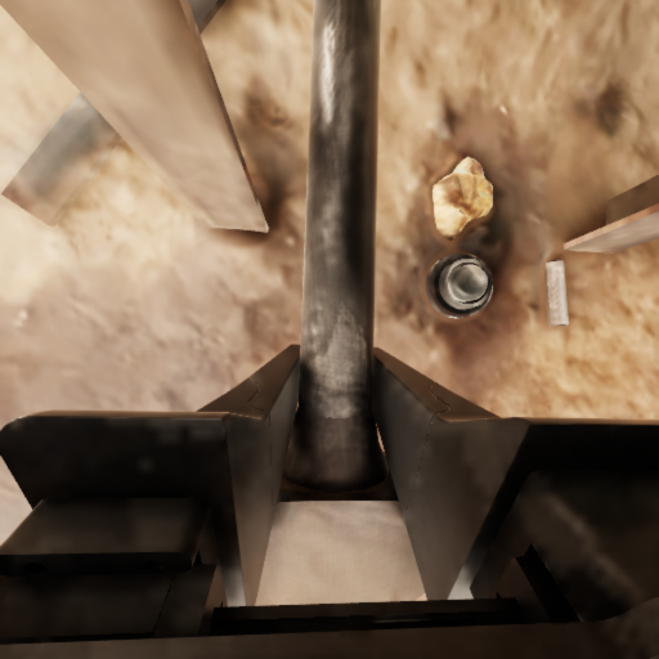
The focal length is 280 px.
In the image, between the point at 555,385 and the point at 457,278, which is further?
the point at 555,385

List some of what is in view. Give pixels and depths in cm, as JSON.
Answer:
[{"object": "short grey rod", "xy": [559, 286], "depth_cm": 18.2}, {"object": "flat steel bar", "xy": [45, 176], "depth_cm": 16.7}]

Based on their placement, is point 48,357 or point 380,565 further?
point 48,357

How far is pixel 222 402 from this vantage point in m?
0.062

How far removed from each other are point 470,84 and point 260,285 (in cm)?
20.0

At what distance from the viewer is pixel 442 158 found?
19.1 centimetres

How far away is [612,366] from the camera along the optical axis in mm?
196

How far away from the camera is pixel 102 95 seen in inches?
3.10

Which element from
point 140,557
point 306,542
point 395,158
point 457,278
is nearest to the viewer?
point 140,557

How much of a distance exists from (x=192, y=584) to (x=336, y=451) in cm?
5.2

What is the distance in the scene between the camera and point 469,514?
2.00 inches

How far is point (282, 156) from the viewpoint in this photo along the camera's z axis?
19.0 centimetres

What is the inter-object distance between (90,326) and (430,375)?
0.730ft

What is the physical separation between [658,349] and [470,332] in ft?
0.469

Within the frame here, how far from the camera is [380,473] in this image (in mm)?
89

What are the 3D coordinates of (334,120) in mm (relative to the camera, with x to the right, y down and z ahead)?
(2, -70, 93)

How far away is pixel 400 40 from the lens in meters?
0.190

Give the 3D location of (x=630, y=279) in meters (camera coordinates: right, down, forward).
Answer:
(0.210, -0.035, 0.193)
